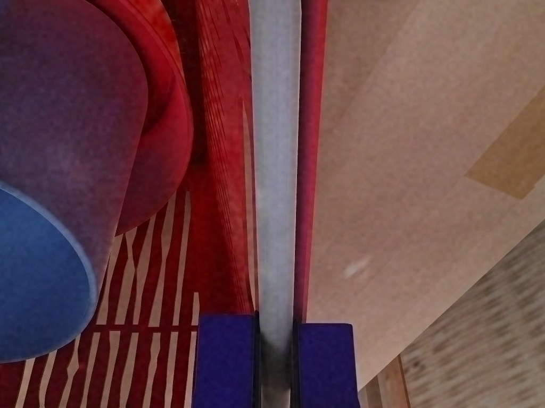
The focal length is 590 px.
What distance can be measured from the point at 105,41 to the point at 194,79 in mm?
49

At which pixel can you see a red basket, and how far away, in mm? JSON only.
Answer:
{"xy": [283, 86], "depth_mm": 74}

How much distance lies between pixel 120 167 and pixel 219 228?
0.07 metres

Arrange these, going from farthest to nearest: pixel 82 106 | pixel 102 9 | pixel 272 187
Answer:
pixel 102 9, pixel 82 106, pixel 272 187

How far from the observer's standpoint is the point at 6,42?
0.543 feet

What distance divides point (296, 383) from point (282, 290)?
17 mm

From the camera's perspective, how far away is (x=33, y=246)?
0.21 m

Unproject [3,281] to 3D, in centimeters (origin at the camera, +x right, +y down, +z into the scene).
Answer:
(-8.9, 2.6, 19.7)

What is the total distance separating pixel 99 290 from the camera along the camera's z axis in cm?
15.9

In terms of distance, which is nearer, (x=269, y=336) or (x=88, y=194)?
(x=269, y=336)

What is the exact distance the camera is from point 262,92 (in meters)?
0.07

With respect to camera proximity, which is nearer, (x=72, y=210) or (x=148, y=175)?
(x=72, y=210)

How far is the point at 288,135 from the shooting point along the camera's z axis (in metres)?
0.08

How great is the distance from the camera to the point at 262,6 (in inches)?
2.64

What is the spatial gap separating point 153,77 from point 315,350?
0.15 m

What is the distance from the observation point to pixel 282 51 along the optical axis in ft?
0.23

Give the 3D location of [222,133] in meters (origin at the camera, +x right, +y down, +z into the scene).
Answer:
(-0.015, -0.021, 0.173)

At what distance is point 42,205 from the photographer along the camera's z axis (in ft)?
0.45
